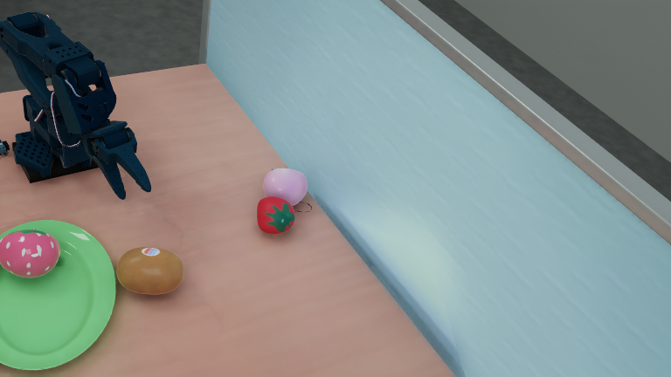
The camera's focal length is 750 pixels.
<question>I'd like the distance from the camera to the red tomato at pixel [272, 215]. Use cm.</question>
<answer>99.3</answer>
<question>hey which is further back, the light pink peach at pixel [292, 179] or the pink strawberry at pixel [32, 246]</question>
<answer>light pink peach</answer>
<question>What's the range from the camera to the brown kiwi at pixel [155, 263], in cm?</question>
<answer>87.0</answer>
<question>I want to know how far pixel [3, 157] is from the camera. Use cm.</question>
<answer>104.2</answer>
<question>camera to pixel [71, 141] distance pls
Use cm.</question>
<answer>97.4</answer>
